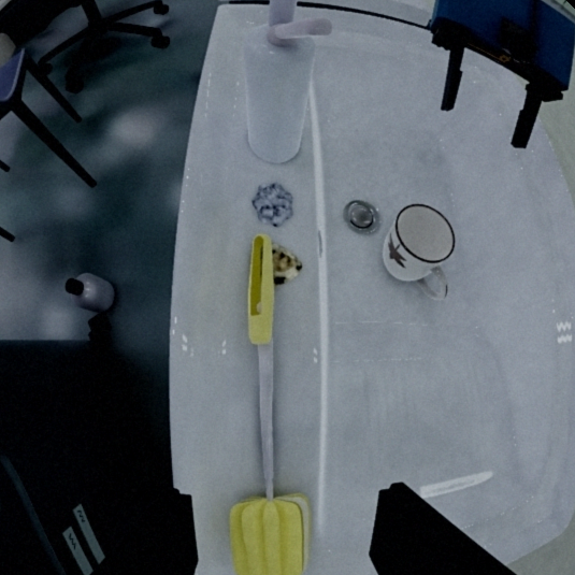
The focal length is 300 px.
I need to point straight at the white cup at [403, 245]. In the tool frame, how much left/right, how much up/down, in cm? You'd move 14.7 cm to the right and 14.8 cm up.
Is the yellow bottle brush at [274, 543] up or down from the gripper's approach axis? Go down.
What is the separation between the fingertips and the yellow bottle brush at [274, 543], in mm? 149 mm in a straight line.
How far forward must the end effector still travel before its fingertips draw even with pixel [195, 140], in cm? Roughly 14.3 cm.
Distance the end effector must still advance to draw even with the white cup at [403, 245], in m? 0.230 m in the pointing direction.
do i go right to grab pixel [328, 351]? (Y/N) Y
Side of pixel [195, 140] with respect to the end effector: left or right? I'd say left.
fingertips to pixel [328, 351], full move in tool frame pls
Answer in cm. Using the gripper's own axes, the move from the fingertips to pixel [328, 351] is 6.7 cm to the right, 3.4 cm up and 27.0 cm forward.
